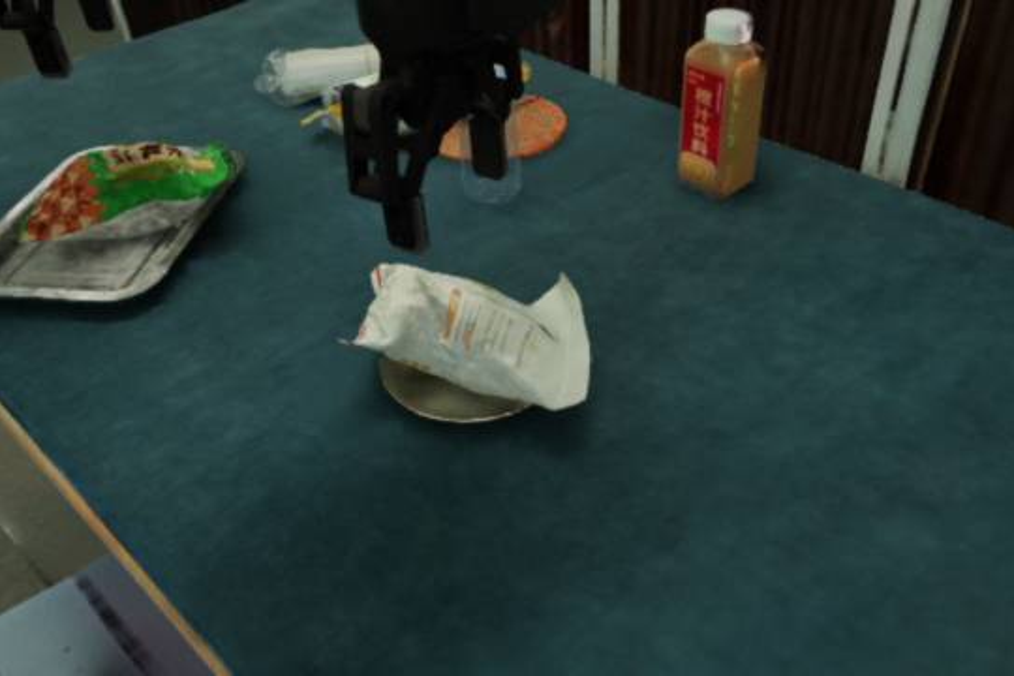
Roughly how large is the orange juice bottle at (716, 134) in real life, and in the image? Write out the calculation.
Physical size ~ 13.9 cm
Opposite edges: (709, 197), (727, 45)
Apparent size = sqrt((727 - 709)**2 + (197 - 45)**2) = 153 px
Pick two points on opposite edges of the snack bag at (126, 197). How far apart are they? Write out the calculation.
Physical size ~ 8.0 cm
Opposite edges: (124, 146), (129, 238)
Apparent size = sqrt((129 - 124)**2 + (238 - 146)**2) = 92 px
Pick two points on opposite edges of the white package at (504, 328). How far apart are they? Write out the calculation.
Physical size ~ 15.2 cm
Opposite edges: (375, 298), (589, 349)
Apparent size = sqrt((589 - 375)**2 + (349 - 298)**2) = 220 px
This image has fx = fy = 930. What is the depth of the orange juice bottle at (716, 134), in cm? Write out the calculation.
Depth = focal length * physical size / apparent size = 930 * 13.9 / 153 = 84.5 cm
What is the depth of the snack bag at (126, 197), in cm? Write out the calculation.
Depth = focal length * physical size / apparent size = 930 * 8.0 / 92 = 80.9 cm
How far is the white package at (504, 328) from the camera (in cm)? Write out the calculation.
Depth = focal length * physical size / apparent size = 930 * 15.2 / 220 = 64.3 cm
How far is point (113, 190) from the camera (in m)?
0.802
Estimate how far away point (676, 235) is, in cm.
81.8
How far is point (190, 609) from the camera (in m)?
0.528
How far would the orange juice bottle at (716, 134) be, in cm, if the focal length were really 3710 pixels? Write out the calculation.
Depth = focal length * physical size / apparent size = 3710 * 13.9 / 153 = 337.1 cm
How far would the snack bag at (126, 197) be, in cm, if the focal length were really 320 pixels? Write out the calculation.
Depth = focal length * physical size / apparent size = 320 * 8.0 / 92 = 27.8 cm
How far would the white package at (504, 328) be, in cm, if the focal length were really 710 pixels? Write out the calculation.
Depth = focal length * physical size / apparent size = 710 * 15.2 / 220 = 49.1 cm
